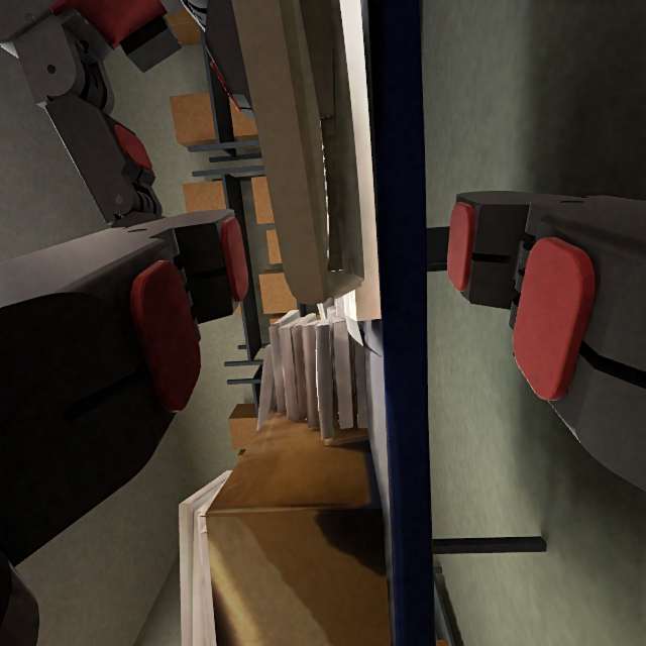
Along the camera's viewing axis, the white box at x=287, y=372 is 49.0 cm out.
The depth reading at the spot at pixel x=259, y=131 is 9.7 cm.
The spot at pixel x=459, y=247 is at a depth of 13.7 cm.
